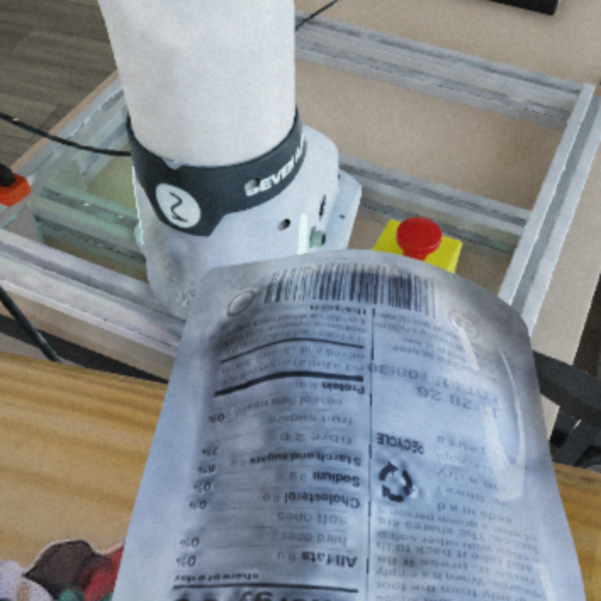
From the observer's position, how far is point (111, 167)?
2.387 feet

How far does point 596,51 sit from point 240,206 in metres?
0.65

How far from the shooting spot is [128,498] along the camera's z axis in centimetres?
22.7

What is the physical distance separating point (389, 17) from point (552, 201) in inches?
16.20

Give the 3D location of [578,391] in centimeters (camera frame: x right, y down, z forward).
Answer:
(20.3, 6.9, 45.8)

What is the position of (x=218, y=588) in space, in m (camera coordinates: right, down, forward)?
(-0.013, 0.047, 0.096)

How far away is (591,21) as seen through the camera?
0.94m

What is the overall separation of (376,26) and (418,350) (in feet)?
2.89

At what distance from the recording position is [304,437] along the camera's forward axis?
0.11 m

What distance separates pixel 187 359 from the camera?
0.436 feet

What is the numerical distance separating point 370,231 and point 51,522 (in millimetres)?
493

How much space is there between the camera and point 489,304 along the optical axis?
5.50 inches

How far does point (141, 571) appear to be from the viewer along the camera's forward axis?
104mm

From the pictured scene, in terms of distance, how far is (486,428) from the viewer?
117 millimetres

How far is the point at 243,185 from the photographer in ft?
1.45

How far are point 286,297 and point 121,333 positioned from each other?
0.47 meters

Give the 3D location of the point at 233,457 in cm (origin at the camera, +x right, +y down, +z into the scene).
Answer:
(-1.2, 2.9, 11.1)

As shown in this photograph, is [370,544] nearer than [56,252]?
Yes

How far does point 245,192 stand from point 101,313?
20.8 cm
